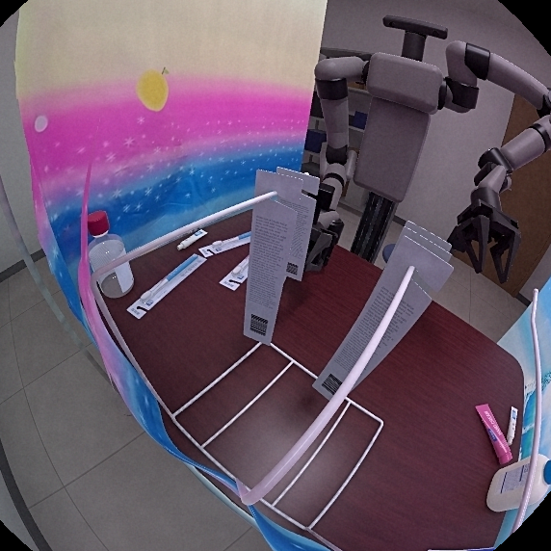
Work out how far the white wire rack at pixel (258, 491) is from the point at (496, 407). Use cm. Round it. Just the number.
62

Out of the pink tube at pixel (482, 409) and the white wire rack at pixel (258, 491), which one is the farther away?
pink tube

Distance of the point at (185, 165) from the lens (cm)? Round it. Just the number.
53

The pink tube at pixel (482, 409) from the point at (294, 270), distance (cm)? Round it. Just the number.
50

